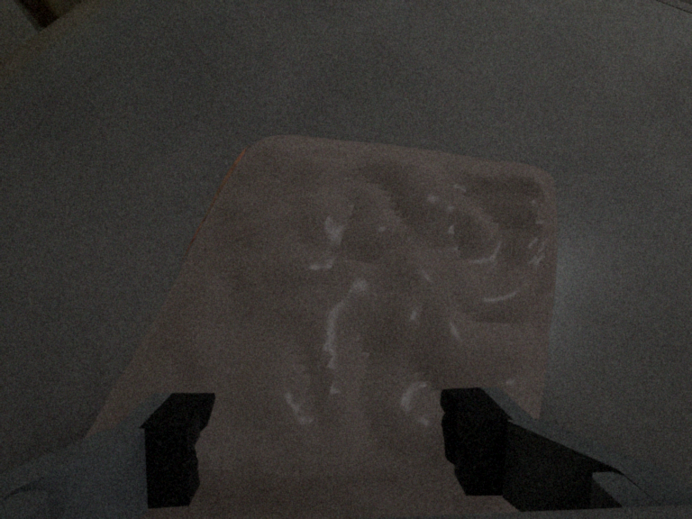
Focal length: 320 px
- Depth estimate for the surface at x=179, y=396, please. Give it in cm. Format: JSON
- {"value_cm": 7.7}
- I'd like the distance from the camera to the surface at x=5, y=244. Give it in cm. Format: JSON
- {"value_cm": 10.4}
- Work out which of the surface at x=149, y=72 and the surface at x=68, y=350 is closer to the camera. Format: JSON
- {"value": "surface at x=68, y=350"}
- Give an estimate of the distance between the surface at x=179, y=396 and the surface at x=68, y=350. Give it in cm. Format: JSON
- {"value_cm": 4.6}
